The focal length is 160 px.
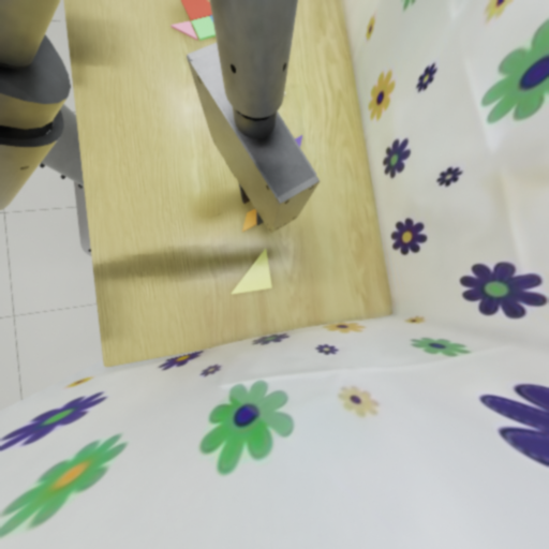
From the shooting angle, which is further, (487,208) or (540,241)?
(487,208)

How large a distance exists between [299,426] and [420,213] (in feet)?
1.172

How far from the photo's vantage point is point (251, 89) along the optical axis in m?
0.099

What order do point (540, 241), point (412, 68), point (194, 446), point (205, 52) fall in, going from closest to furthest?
1. point (194, 446)
2. point (205, 52)
3. point (540, 241)
4. point (412, 68)

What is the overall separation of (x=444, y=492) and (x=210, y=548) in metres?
0.101

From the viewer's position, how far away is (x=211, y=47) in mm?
137

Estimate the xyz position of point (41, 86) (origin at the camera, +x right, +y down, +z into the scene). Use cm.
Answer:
(-9.2, -7.4, 6.2)

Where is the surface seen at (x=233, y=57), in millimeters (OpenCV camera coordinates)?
(-23, -119, 87)

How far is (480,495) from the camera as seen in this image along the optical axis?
6.9 centimetres

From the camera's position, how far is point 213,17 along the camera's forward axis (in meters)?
0.080

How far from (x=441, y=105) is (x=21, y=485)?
56.4 cm

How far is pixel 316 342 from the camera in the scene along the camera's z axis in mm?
217

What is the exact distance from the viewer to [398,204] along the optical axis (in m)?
0.311

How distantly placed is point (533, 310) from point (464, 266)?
0.247 feet

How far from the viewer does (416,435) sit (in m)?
0.094

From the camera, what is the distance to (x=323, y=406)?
117 mm

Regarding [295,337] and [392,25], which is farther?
[392,25]
